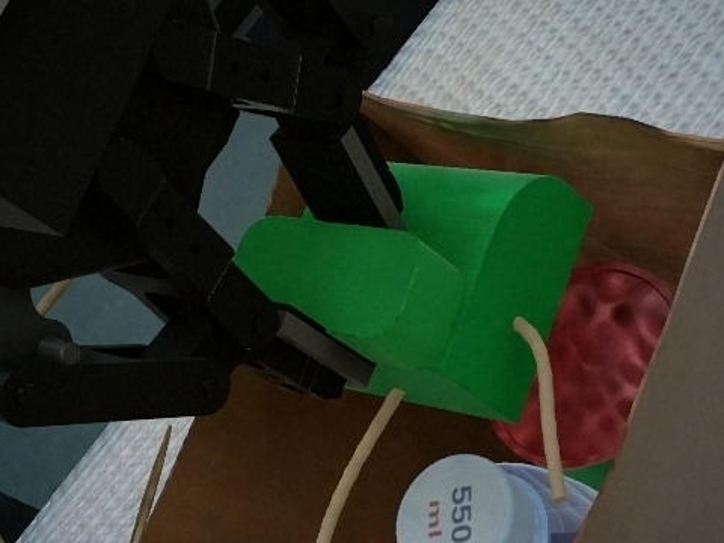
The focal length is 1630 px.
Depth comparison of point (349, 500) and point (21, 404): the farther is point (349, 500).
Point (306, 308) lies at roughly 38.2 cm from the camera.
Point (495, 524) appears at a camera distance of 42.1 cm.
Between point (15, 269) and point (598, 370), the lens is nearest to point (15, 269).
